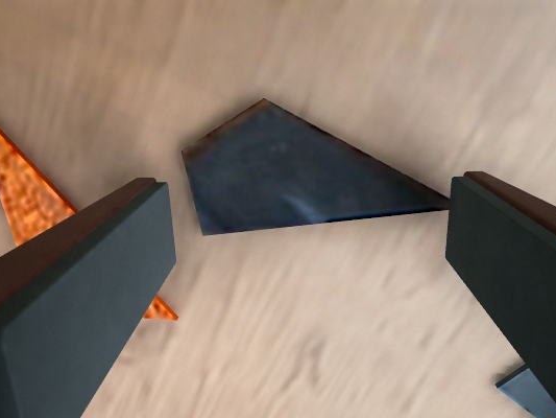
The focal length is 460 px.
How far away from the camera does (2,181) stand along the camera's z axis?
11.1 cm

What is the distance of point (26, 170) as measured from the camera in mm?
110

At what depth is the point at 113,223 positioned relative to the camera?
7.5 cm

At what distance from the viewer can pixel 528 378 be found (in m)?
0.12

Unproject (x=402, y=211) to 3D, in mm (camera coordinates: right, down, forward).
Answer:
(30, 1, 108)

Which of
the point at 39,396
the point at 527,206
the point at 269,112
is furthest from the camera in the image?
the point at 269,112

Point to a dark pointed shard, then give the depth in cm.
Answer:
[241, 156], 10.6 cm

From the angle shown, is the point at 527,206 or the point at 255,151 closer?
the point at 527,206

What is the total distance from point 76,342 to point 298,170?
0.06m

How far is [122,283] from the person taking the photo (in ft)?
0.25

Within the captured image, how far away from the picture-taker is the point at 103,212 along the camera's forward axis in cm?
7.8

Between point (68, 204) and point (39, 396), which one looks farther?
point (68, 204)

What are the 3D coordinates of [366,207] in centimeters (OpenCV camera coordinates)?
(2.1, 0.0, 10.8)

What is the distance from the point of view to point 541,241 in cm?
6.1

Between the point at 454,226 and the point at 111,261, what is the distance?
0.225 ft

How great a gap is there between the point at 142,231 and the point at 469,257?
0.205 feet

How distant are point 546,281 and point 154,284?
68mm

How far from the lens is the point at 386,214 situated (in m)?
0.11
